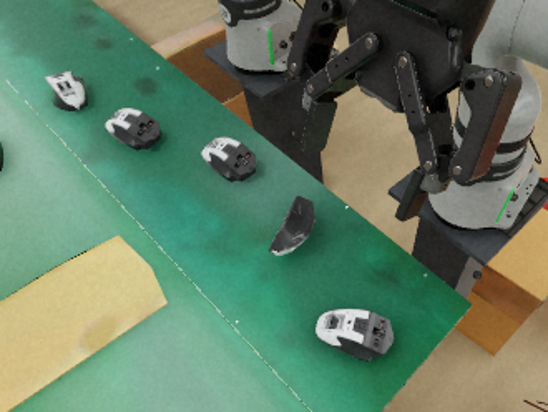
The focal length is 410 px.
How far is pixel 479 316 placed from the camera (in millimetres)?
1141

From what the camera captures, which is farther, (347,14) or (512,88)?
(347,14)

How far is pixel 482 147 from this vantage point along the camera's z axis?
0.679 ft

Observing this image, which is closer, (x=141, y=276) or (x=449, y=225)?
(x=449, y=225)

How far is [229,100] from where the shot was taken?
63.23 inches

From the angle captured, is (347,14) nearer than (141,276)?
Yes

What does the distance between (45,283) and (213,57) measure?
2.070 feet

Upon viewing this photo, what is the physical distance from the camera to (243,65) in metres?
1.019

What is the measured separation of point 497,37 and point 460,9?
1.027 ft

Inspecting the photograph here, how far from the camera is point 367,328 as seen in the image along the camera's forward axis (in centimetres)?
56.4

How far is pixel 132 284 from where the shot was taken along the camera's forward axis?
28.50 inches

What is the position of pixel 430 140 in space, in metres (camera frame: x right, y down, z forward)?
(0.092, -0.036, 0.229)

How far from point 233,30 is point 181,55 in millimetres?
905

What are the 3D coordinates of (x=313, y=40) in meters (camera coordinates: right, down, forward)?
(0.032, -0.104, 0.290)

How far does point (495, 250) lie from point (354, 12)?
546 millimetres

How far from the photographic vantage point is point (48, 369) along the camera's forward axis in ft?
2.148

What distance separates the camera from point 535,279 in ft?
3.026
